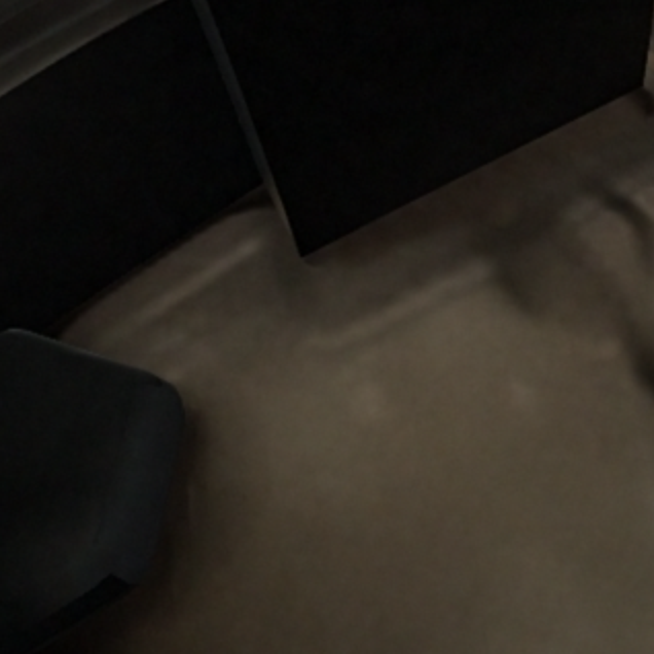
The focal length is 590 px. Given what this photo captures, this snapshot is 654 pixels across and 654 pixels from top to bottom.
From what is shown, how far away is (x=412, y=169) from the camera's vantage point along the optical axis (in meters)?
0.145

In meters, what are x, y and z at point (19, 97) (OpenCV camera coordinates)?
(-0.065, -0.050, 0.108)

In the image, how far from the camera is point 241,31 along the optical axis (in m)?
0.099

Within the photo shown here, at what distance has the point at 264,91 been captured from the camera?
110 millimetres

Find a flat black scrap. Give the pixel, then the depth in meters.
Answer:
(46, 469), 0.108 meters

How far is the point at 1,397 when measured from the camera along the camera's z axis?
0.120 meters

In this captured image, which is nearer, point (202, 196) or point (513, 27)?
point (513, 27)

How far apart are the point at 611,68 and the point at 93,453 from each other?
17.1 cm

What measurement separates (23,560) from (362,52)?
4.85 inches

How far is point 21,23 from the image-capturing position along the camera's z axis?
0.425 ft

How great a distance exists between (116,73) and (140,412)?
0.247 feet

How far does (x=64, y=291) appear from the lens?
5.85 inches

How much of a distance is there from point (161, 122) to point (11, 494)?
0.093m

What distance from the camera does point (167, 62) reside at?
0.123 metres

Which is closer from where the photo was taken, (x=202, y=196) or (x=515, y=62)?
(x=515, y=62)

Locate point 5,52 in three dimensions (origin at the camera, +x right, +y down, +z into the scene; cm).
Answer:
(-7.8, -6.9, 12.0)

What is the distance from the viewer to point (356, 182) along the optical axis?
140 mm
